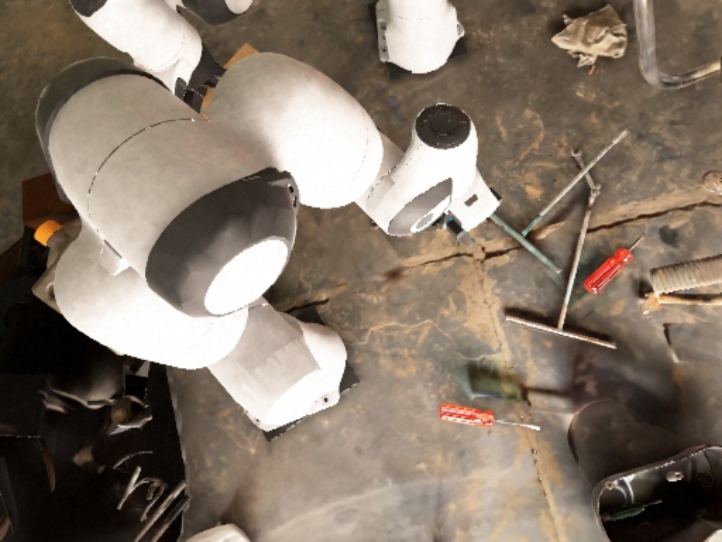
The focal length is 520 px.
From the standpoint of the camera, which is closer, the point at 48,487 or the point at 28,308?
the point at 48,487

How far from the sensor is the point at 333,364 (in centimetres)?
92.2

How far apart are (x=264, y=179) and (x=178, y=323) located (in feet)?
0.528

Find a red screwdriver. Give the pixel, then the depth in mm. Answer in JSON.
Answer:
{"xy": [615, 261], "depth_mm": 917}

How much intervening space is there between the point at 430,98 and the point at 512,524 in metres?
0.824

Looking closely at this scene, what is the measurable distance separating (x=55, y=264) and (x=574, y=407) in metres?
0.859

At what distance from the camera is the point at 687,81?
758 mm

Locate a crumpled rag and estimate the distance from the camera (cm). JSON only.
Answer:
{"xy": [604, 26], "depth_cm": 103.6}

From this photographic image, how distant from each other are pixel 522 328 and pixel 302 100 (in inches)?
27.39

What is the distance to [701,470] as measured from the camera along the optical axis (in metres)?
0.833

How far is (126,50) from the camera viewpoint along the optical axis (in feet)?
2.173

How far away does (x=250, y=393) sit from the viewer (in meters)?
0.603

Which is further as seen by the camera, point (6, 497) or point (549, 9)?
point (549, 9)

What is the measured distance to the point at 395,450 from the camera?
0.925m

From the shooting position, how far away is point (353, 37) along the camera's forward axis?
1.170 meters

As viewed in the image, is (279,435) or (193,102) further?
(279,435)

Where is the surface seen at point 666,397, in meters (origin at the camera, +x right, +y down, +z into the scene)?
(0.512, 0.211, 0.872)

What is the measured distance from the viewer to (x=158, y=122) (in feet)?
1.109

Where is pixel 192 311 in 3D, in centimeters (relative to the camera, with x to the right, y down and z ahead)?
(-10.9, 2.6, 33.5)

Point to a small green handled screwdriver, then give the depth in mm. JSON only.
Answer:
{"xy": [631, 511], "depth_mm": 821}
